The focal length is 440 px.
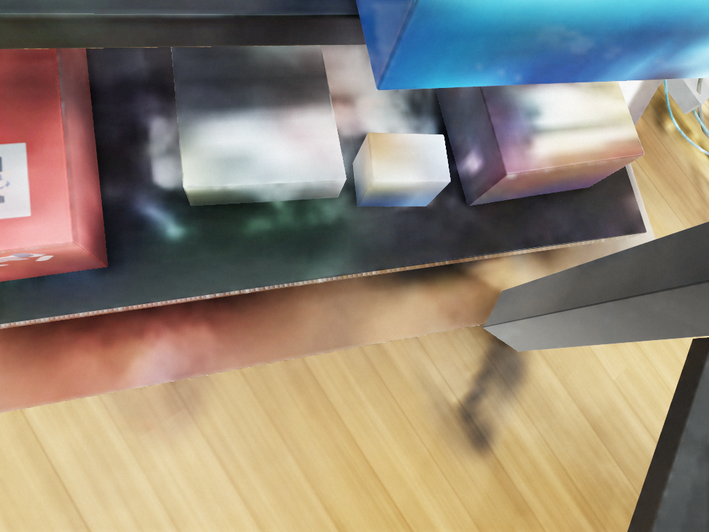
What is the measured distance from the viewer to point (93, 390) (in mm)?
400

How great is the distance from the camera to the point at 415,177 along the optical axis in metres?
0.356

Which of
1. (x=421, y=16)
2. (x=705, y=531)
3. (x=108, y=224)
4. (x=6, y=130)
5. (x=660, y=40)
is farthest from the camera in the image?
(x=108, y=224)

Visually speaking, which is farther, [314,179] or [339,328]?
[339,328]

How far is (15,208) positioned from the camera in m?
0.272

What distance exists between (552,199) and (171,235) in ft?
1.166

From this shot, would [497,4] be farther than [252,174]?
No

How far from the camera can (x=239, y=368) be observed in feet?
1.411

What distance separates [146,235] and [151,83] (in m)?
0.137

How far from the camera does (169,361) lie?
0.418 metres

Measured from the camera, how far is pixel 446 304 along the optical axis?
490 mm

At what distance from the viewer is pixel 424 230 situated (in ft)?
1.324

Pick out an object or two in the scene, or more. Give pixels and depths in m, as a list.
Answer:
- small box (401,165): 0.356 m

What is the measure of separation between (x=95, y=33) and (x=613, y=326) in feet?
1.224

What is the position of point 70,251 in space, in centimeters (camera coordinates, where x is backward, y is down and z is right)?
(-28.9, -1.0, -18.5)

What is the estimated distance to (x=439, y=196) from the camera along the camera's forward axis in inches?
16.33

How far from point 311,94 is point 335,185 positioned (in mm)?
78

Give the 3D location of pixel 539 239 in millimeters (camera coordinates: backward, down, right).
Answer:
(-427, -26, 177)
